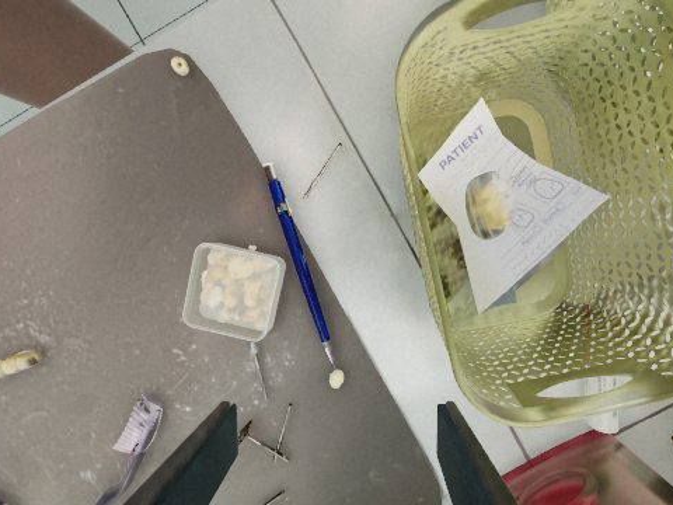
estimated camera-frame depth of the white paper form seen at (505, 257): 16.7 centimeters
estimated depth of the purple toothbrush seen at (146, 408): 20.6 centimeters
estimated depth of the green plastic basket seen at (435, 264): 10.4 centimeters
